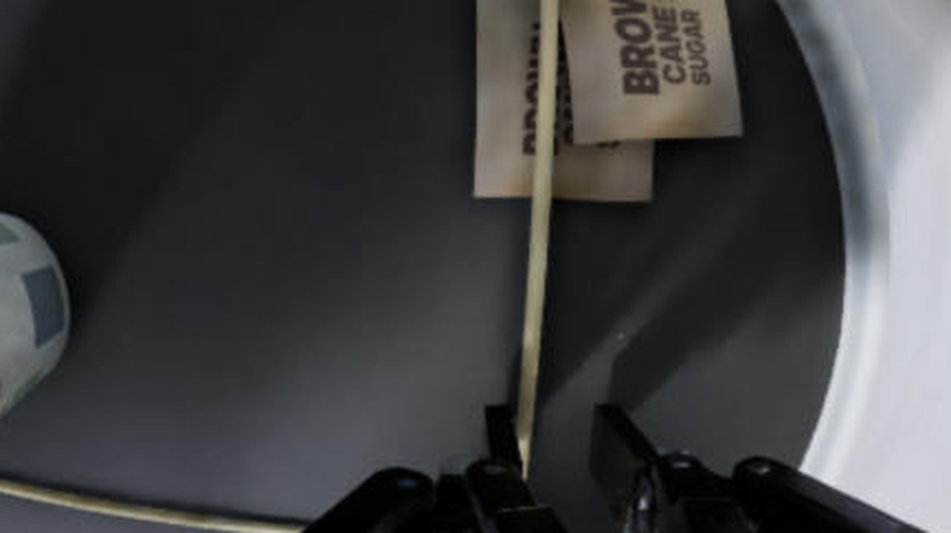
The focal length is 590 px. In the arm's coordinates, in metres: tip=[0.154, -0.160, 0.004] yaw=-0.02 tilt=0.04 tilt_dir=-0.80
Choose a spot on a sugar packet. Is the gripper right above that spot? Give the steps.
Sugar packet: at (497, 86)
Spot straight below the gripper: (539, 417)
Error right in the image ≈ -0.018 m
Error up in the image ≈ 0.098 m
Image right, in the arm's axes = (cos(yaw), sin(yaw)) = (cos(-0.02), sin(-0.02)) = (1.000, -0.020)
Image up, in the arm's axes = (-sin(yaw), cos(yaw)) = (0.020, 1.000)
Move = error right * image right + error up * image up = -0.018 * (1.000, -0.020) + 0.098 * (0.020, 1.000) = (-0.016, 0.098) m
Target = tip + move = (0.154, -0.160) + (-0.016, 0.098) = (0.138, -0.062) m
Length of the move = sqrt((-0.016)^2 + 0.098^2) = 0.099 m
Lined up (within 0.02 m)? 0.099 >= 0.02, so no
